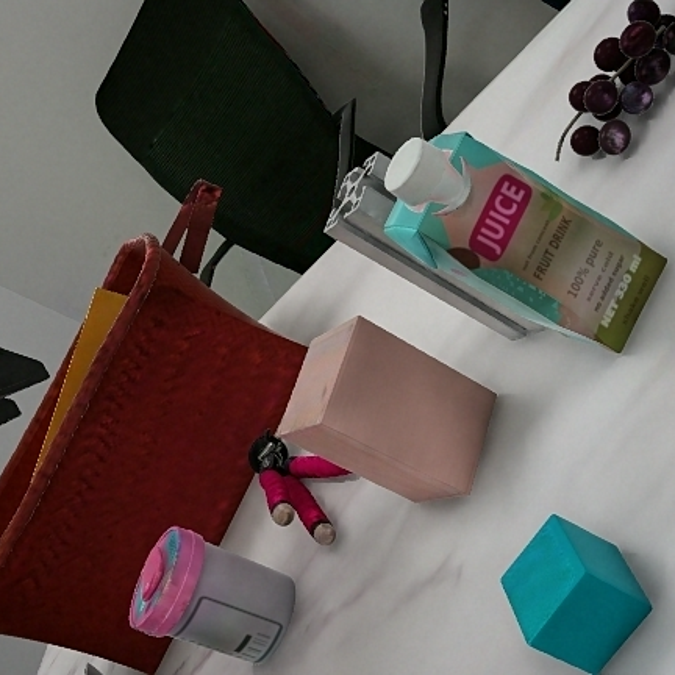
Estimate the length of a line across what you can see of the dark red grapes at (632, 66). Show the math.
Actual size ≈ 9.3 cm
Edge pixels: (575, 151), (668, 14)
Size in pixels = sqrt((668 - 575)^2 + (151 - 14)^2) = 166 px
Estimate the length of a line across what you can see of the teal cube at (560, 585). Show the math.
Actual size ≈ 5.3 cm
Edge pixels: (520, 553), (627, 639)
Size in pixels = sqrt((627 - 520)^2 + (639 - 553)^2) = 137 px
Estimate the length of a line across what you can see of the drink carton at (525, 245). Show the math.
Actual size ≈ 6.6 cm
Edge pixels: (495, 301), (557, 187)
Size in pixels = sqrt((557 - 495)^2 + (301 - 187)^2) = 130 px
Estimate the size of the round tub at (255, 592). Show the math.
Actual size ≈ 7.2 cm
Edge pixels: (193, 591), (287, 629)
Size in pixels = sqrt((287 - 193)^2 + (629 - 591)^2) = 101 px
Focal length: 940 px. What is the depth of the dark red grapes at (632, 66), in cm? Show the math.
Distance = focal length * actual size / size in pixels = 940 * 9.3 / 166 = 52.7 cm
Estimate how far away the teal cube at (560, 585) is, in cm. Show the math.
Distance = focal length * actual size / size in pixels = 940 * 5.3 / 137 = 36.4 cm
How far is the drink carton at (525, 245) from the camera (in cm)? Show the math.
Distance = focal length * actual size / size in pixels = 940 * 6.6 / 130 = 47.7 cm
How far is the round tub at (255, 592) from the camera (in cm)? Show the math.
Distance = focal length * actual size / size in pixels = 940 * 7.2 / 101 = 67.0 cm
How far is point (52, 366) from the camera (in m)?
2.232
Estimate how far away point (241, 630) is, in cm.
62.8
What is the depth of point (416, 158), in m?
0.411
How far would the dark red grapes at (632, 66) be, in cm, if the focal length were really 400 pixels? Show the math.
Distance = focal length * actual size / size in pixels = 400 * 9.3 / 166 = 22.4 cm
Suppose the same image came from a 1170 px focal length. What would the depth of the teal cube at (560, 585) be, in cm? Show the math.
Distance = focal length * actual size / size in pixels = 1170 * 5.3 / 137 = 45.3 cm
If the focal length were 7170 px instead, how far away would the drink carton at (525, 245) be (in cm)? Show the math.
Distance = focal length * actual size / size in pixels = 7170 * 6.6 / 130 = 364.0 cm
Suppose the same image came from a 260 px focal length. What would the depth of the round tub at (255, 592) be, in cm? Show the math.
Distance = focal length * actual size / size in pixels = 260 * 7.2 / 101 = 18.5 cm
